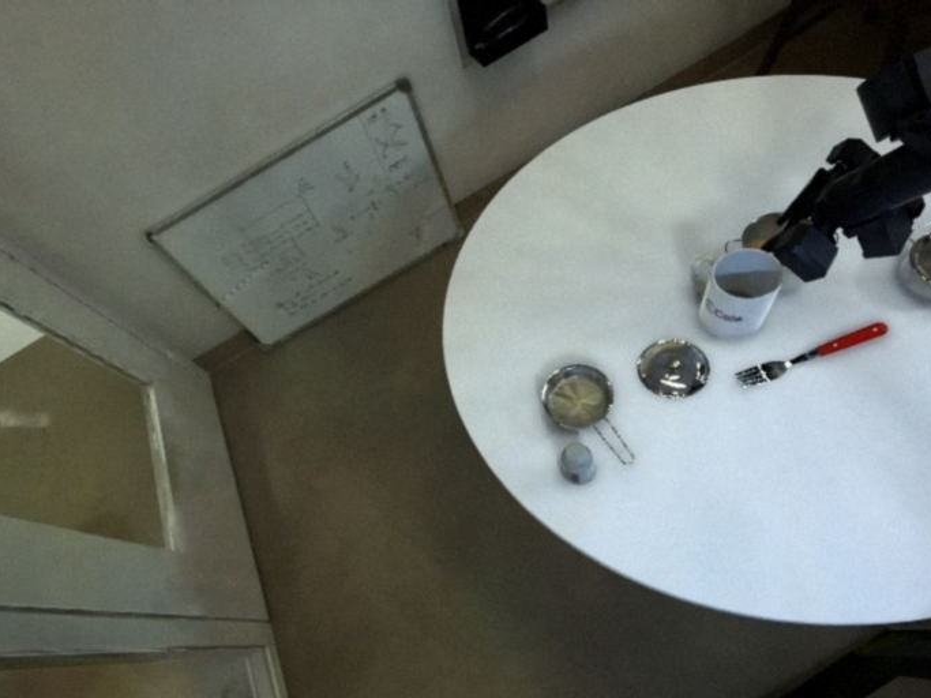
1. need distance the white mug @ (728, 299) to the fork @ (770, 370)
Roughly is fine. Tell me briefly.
About 0.12 meters.
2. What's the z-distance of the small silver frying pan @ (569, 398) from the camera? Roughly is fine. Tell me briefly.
It's about 0.75 meters away.
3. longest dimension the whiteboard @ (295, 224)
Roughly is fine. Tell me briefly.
I'd guess 0.89 meters.
